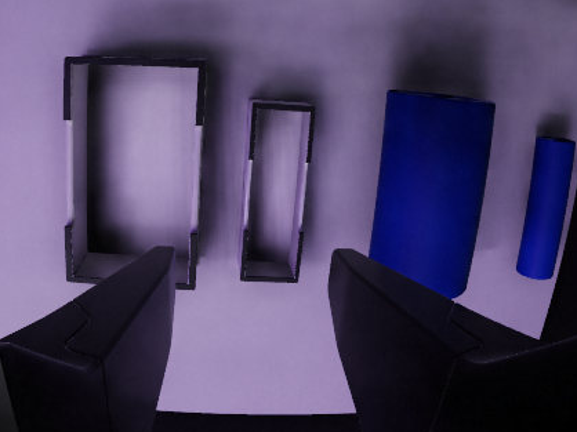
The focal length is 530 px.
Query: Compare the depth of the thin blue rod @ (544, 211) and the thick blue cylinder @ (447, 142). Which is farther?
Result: the thin blue rod
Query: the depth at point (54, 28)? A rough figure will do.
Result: ~14 cm
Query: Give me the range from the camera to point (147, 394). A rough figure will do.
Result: ~8 cm
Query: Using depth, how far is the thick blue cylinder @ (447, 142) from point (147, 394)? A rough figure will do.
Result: ~10 cm
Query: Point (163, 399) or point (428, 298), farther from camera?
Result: point (163, 399)
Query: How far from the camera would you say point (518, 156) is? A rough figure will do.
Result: ~18 cm
